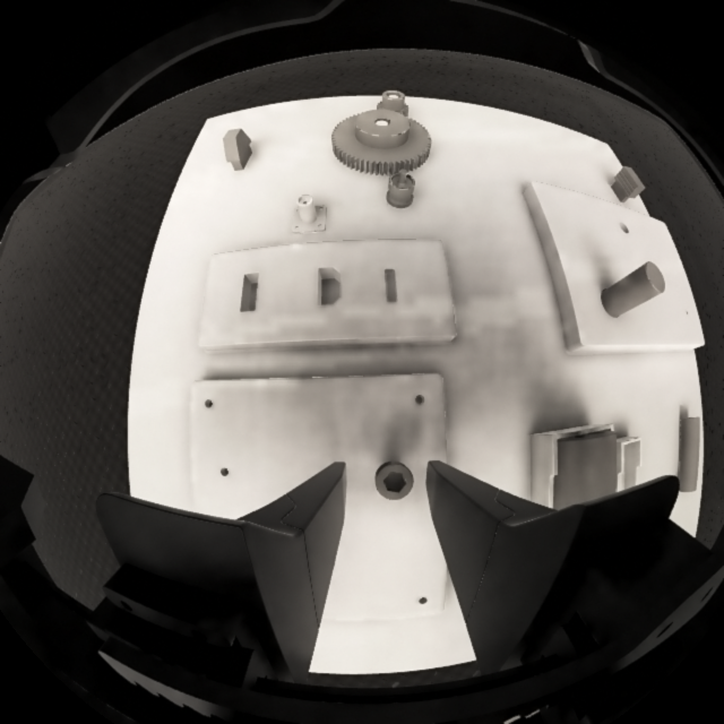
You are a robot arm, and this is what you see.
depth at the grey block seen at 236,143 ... 13.7 centimetres
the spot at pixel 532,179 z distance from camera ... 15.7 centimetres
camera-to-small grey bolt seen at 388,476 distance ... 10.0 centimetres
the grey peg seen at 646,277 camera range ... 8.9 centimetres
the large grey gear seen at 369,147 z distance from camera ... 14.8 centimetres
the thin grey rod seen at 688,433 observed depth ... 11.0 centimetres
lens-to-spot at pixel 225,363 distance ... 13.1 centimetres
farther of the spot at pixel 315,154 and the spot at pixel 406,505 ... the spot at pixel 315,154
